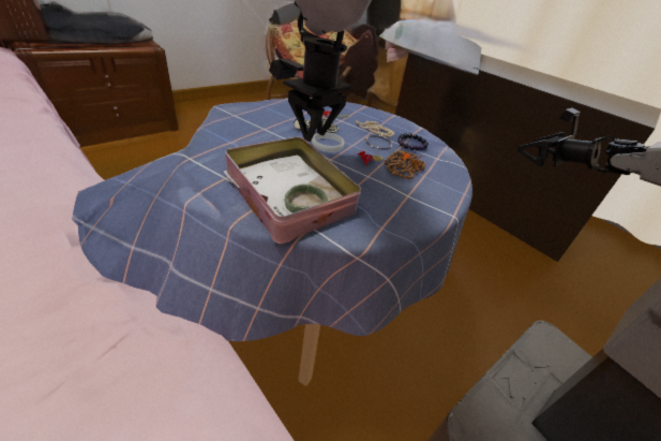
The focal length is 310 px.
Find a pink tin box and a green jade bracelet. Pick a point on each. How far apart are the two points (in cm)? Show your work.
Pink tin box: pixel (339, 208), depth ≈ 49.0 cm
Green jade bracelet: pixel (298, 189), depth ≈ 53.2 cm
Gap across the image ≈ 7.8 cm
Depth gap = 53.2 - 49.0 = 4.2 cm
Straight-line distance = √(gap across the image² + depth gap²) = √(7.8² + 4.2²) = 8.9 cm
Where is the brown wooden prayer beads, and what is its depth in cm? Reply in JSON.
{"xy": [402, 155], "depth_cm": 71.2}
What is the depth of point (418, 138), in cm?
80.7
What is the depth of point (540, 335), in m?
0.899
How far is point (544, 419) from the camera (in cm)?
67.7
